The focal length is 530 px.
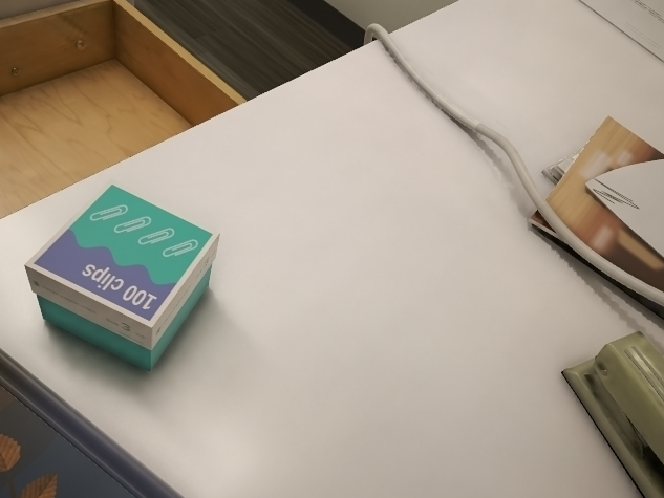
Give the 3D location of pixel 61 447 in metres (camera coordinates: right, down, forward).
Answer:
(-0.120, 0.088, 0.234)

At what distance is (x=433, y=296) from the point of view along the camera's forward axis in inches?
15.70

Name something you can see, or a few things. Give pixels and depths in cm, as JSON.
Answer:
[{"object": "power cord", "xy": [446, 104], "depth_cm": 53.8}]

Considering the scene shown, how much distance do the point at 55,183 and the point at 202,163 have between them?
0.233 meters

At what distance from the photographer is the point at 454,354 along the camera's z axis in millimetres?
373

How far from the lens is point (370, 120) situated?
0.503m

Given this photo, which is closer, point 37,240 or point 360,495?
point 360,495

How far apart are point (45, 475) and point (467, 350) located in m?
0.268

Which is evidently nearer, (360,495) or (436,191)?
(360,495)

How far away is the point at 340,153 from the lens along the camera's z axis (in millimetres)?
463

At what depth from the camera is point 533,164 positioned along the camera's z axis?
0.535m

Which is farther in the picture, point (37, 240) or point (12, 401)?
point (37, 240)

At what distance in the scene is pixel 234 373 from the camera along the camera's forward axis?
32.0 cm

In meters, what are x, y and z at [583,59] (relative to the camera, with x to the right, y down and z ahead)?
(0.339, -0.256, 0.710)

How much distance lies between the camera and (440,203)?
1.513 feet

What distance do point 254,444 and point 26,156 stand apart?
1.431 feet

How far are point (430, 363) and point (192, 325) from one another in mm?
162

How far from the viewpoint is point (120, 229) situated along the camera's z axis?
11.45 inches
